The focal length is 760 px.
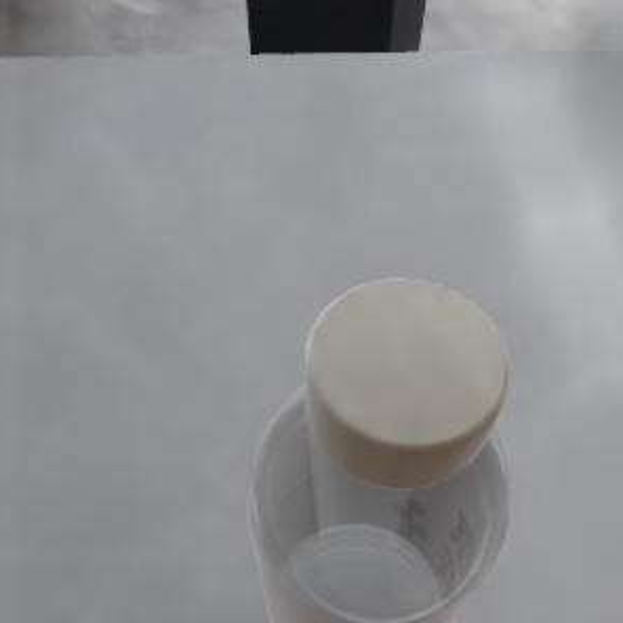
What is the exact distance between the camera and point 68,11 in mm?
1743

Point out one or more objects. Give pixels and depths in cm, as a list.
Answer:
- plastic bottle (360, 609): 16.9 cm

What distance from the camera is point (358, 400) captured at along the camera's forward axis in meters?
0.13

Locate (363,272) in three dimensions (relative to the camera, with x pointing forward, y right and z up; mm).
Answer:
(443, 30, 20)

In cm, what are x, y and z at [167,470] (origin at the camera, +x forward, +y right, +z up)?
(37.2, -6.8, -7.7)

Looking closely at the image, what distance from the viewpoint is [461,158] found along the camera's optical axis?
0.50 metres

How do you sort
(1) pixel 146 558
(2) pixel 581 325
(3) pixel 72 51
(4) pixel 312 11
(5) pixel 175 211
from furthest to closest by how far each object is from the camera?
(3) pixel 72 51 → (4) pixel 312 11 → (5) pixel 175 211 → (2) pixel 581 325 → (1) pixel 146 558

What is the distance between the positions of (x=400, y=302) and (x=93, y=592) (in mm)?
255

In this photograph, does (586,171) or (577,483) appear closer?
(577,483)

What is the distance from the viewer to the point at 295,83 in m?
0.53

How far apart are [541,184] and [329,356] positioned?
1.265ft

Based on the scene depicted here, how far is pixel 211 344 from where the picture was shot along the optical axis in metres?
0.41

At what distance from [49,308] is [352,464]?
31.9 centimetres

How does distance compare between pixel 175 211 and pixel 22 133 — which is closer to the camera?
pixel 175 211

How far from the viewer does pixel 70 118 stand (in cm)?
50.4

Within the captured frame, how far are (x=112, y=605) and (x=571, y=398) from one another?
0.25 meters

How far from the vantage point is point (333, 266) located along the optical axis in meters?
0.45

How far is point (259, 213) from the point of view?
0.47 m
